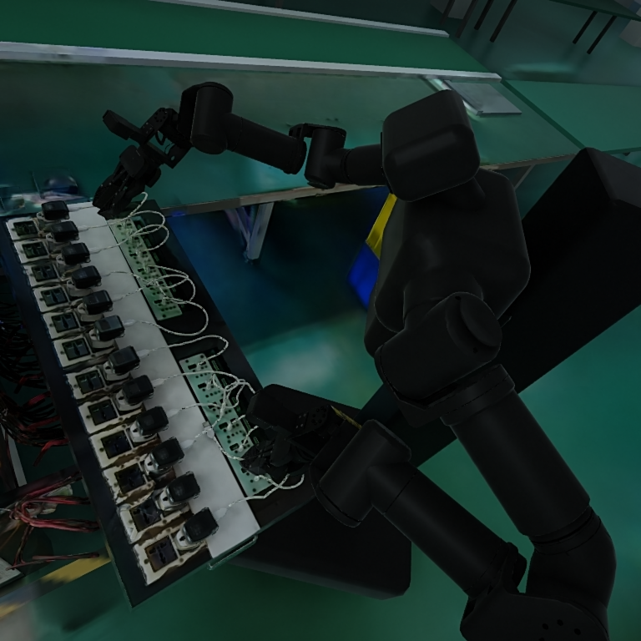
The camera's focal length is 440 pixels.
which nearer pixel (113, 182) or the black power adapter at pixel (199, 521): black power adapter at pixel (199, 521)
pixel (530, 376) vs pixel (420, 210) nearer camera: pixel (420, 210)
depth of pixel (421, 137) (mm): 528
